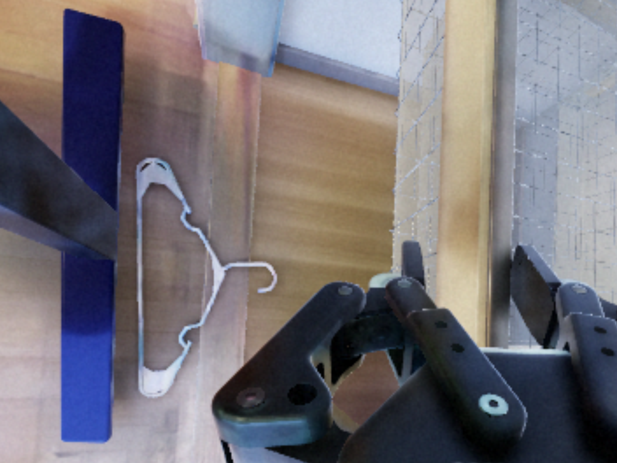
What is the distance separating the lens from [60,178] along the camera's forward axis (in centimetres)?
48.0

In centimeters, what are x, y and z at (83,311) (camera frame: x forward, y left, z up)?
(67.0, 33.5, -13.7)

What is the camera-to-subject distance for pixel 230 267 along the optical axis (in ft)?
2.60

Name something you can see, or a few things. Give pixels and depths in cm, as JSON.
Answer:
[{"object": "white hanger", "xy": [155, 383], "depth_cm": 72.5}]

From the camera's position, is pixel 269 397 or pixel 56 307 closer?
pixel 269 397

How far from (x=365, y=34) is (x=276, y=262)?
47.2 centimetres

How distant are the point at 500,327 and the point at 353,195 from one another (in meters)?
0.75

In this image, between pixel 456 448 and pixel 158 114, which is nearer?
pixel 456 448

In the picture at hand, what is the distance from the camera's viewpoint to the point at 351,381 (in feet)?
2.59

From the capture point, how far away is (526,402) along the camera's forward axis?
2.64 inches

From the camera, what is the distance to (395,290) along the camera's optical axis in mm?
112

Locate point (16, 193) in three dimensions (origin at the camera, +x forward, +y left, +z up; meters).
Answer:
(0.384, 0.228, 0.022)

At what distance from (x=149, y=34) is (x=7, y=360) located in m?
0.63

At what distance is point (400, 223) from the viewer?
0.990ft

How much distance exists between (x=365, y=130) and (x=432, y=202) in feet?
2.33

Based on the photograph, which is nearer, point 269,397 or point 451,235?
point 269,397

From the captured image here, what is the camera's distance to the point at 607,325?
0.08 meters

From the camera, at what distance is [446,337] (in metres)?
0.08
